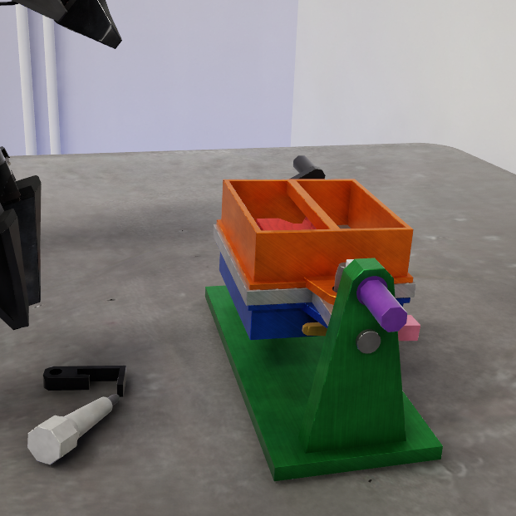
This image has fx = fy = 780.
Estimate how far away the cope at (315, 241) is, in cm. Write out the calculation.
Actual size ≈ 13.0 cm
Endpoints: (225, 242), (412, 241)
Apparent size = √((412 − 225)² + (242 − 241)²) = 187 px
Distance from the camera = focal length × actual size ÷ apparent size = 780 × 13.0 ÷ 187 = 54.2 cm
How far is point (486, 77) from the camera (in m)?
1.174
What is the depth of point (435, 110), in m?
1.310
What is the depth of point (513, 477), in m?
0.460
